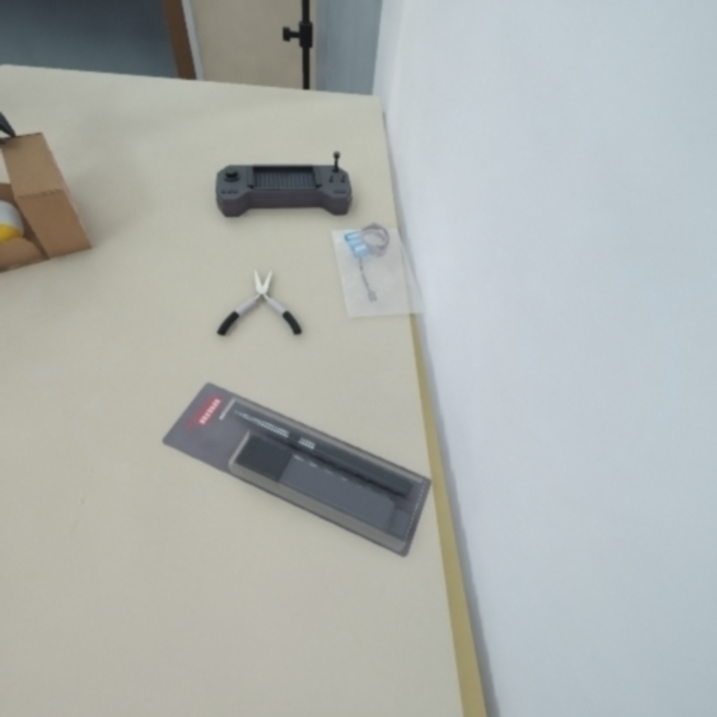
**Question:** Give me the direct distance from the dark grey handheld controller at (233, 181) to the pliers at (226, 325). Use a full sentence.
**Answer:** Between the dark grey handheld controller at (233, 181) and the pliers at (226, 325), the distance is 280 millimeters.

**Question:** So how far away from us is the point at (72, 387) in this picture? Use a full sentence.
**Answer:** The camera's distance to the point at (72, 387) comes out to 490 millimeters.

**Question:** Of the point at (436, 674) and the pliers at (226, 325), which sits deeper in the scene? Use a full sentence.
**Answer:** Seen from the camera, of the point at (436, 674) and the pliers at (226, 325) the further one is the pliers at (226, 325).

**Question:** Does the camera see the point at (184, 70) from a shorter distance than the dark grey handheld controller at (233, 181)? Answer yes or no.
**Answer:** No.

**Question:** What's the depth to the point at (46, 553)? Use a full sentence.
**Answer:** In this image, the depth of the point at (46, 553) is roughly 392 millimeters.

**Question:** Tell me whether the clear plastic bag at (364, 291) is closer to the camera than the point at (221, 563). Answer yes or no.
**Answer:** No.

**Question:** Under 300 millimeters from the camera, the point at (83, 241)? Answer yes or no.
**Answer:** No.

